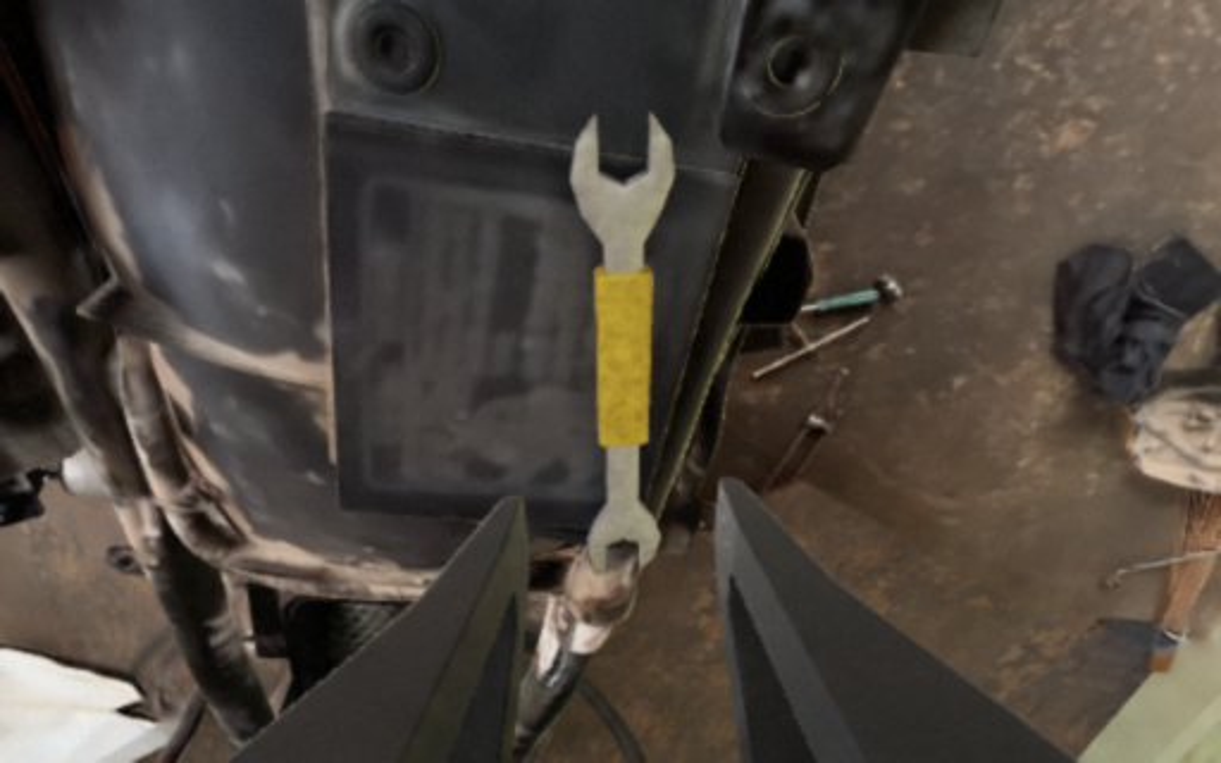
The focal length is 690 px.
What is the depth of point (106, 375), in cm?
21.6
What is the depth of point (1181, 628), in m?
1.386
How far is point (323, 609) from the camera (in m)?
0.460
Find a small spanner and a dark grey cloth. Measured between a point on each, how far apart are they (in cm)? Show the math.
Small spanner: pixel (630, 199), depth ≈ 13.8 cm
Dark grey cloth: pixel (1100, 320), depth ≈ 98.6 cm
Gap across the image ≈ 69.4 cm
Depth gap = 98.6 - 13.8 = 84.8 cm
Straight-line distance = √(gap across the image² + depth gap²) = √(69.4² + 84.8²) = 109.6 cm
